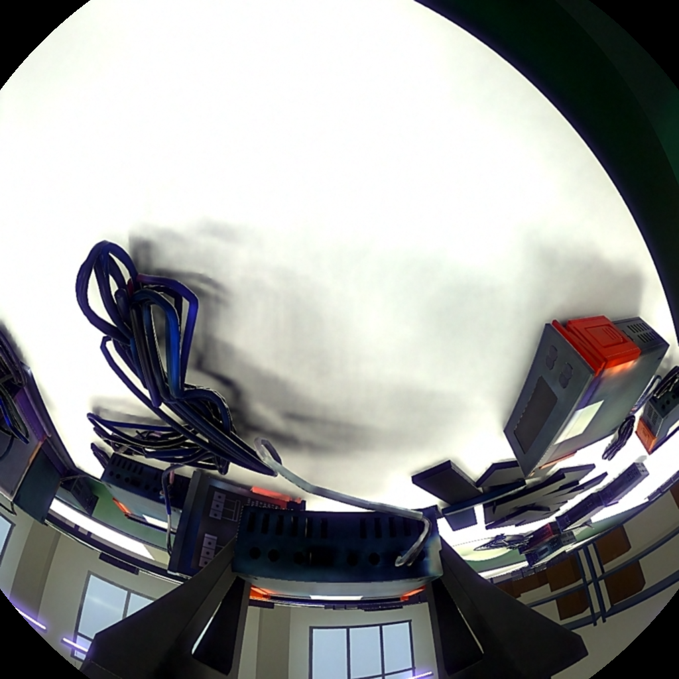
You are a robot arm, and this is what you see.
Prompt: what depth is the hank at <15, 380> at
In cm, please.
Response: about 10.8 centimeters

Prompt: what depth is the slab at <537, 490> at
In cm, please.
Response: about 19.4 centimeters

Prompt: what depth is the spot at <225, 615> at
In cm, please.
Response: about 6.6 centimeters

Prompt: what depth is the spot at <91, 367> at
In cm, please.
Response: about 11.6 centimeters

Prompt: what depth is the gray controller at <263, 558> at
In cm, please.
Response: about 7.5 centimeters

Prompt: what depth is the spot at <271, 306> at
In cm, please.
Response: about 9.9 centimeters

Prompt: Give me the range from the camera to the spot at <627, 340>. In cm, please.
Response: about 8.2 centimeters

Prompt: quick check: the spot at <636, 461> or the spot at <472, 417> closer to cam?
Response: the spot at <472, 417>

